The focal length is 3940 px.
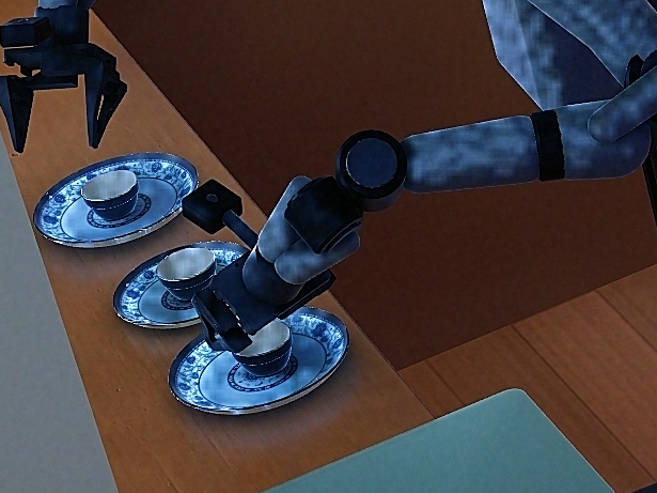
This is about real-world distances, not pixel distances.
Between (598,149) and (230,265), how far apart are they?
36.4cm

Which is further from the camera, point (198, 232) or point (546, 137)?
point (198, 232)

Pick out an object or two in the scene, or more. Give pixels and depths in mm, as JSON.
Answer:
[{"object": "bowl", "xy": [114, 185], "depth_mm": 4107}]

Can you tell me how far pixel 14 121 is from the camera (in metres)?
4.044

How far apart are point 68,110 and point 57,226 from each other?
0.278 meters

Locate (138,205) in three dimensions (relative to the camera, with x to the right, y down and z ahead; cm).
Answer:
(-19.8, -4.2, 409.6)

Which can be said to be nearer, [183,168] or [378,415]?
[378,415]

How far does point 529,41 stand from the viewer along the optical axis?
3.830 metres

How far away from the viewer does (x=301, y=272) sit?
3.575 metres

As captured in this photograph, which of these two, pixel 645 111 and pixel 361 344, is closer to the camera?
pixel 645 111

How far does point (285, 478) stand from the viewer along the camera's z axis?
358.5 centimetres

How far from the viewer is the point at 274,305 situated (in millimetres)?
3629

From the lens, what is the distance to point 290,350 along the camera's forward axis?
373.1 centimetres

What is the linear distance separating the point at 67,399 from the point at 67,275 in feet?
5.754

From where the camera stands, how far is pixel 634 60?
355.2cm

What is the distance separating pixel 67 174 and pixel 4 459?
1952 mm

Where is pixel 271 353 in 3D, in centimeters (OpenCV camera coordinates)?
(-5.3, 10.1, 371.0)

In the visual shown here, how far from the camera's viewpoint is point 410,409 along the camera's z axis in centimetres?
363.5
